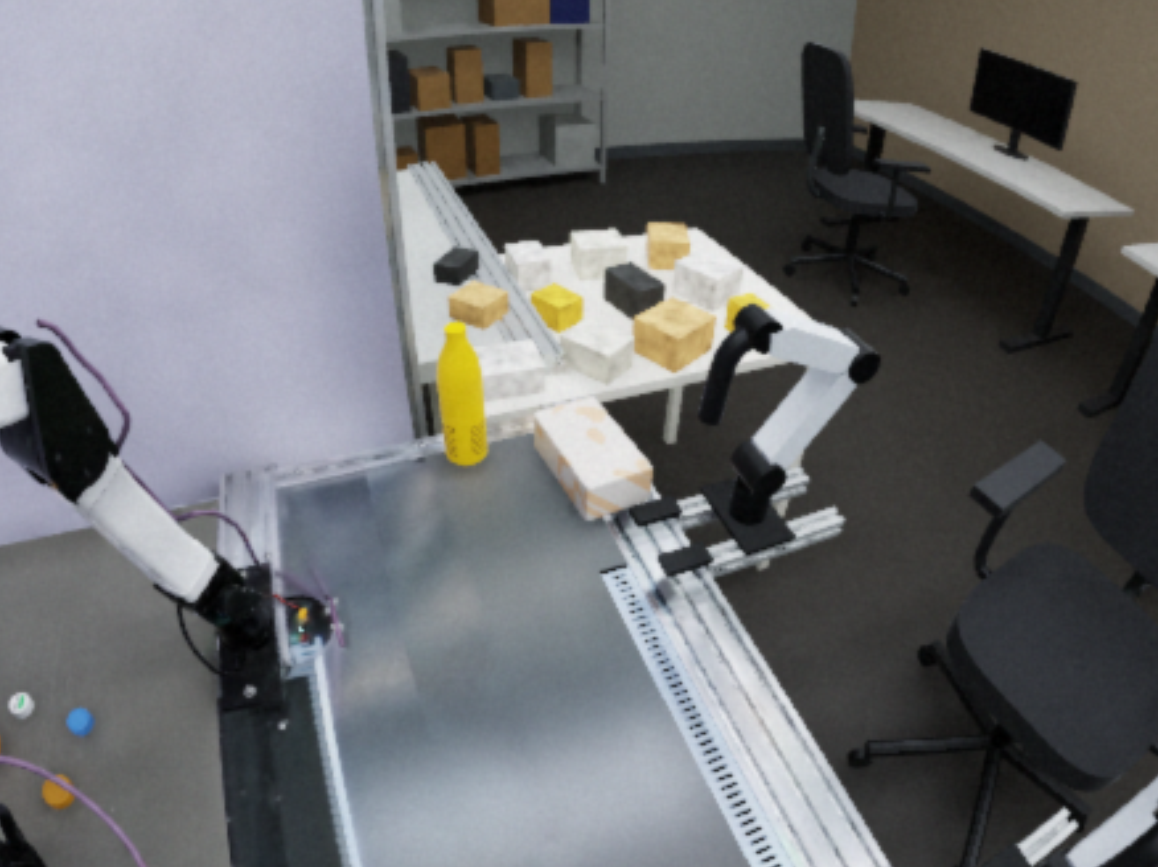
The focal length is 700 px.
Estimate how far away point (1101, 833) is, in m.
0.396
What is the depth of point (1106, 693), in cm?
91.3
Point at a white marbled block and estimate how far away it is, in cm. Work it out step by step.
Pixel: (582, 347)
Edge pixels: (560, 337), (631, 365)
Span in pixels = sqrt((631 - 560)^2 + (365 - 337)^2) = 76 px
True span: about 13.7 cm
Distance from the camera = focal length * true span / span in pixels = 700 * 13.7 / 76 = 126.2 cm
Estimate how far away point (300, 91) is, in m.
0.718
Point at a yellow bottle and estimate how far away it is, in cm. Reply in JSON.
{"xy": [456, 397], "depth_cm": 92.4}
